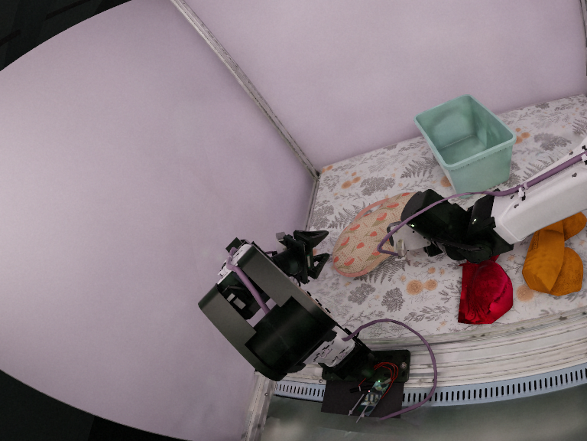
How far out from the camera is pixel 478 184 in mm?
627

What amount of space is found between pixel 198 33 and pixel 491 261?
1057 mm

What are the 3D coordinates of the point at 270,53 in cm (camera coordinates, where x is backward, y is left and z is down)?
(-83.8, 7.5, -55.3)

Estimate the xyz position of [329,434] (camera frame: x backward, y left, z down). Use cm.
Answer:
(-48.7, -7.6, 45.5)

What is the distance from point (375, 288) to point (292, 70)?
733 mm

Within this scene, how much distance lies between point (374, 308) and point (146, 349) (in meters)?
0.516

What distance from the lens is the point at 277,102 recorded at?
0.987m

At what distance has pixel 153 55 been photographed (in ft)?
2.025

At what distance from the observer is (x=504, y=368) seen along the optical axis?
38.0cm

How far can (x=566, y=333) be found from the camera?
33.2cm

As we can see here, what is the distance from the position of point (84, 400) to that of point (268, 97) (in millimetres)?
1036

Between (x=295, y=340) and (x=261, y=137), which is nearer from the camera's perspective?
(x=295, y=340)

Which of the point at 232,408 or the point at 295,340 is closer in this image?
the point at 295,340

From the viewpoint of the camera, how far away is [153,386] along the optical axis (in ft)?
1.526

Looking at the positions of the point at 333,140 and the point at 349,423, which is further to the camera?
the point at 333,140

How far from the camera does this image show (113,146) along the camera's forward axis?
1.664ft

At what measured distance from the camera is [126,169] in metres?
0.528
